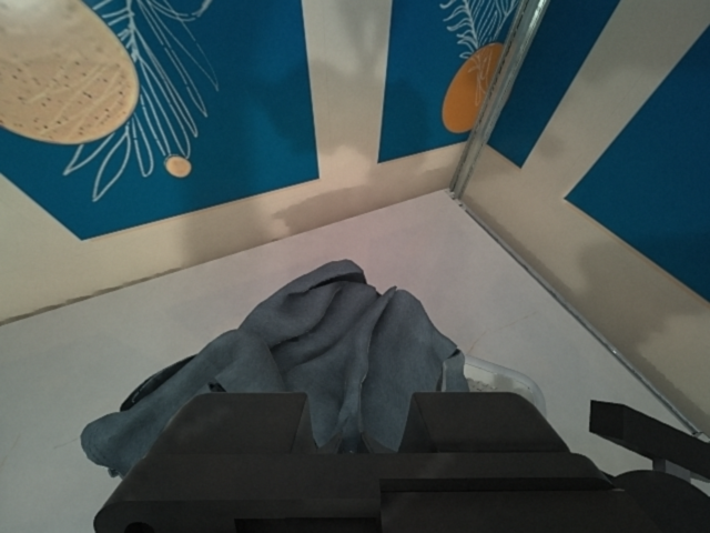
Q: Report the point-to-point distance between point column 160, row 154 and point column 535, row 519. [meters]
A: 0.512m
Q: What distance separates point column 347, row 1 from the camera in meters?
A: 0.354m
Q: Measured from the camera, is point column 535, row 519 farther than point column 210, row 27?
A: no
